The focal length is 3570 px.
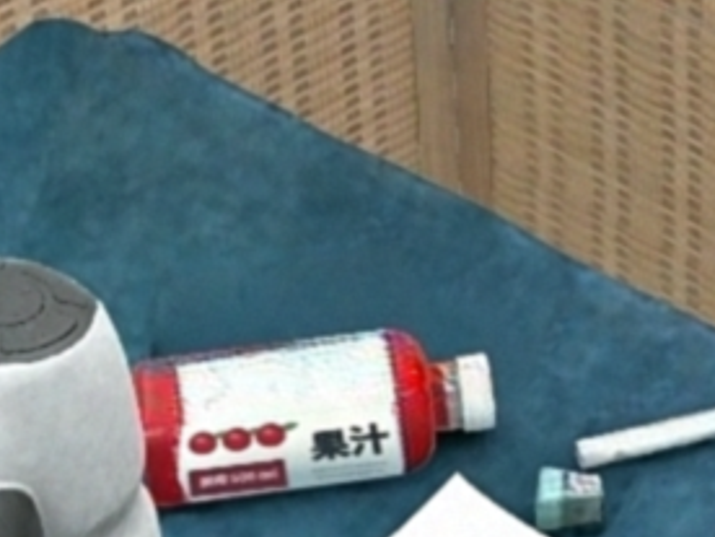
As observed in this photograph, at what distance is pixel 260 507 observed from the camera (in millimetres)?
1836

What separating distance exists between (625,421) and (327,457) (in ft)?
0.528

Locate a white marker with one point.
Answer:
(685, 429)

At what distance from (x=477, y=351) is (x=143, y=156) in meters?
0.255

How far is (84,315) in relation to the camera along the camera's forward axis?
1.352 metres

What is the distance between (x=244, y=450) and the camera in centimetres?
181.3

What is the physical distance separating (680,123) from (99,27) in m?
0.401

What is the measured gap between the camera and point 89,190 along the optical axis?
2027 mm

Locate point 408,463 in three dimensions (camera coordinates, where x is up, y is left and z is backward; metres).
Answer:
(-0.100, -0.026, -1.832)

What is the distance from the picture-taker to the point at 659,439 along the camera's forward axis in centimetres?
183.4

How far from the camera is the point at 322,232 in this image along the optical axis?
78.20 inches

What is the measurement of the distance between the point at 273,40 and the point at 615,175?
26.4 centimetres

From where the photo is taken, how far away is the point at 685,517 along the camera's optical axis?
1808mm

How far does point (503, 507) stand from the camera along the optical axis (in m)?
1.823

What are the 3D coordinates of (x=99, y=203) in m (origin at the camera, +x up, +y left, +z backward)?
(0.036, 0.145, -2.018)
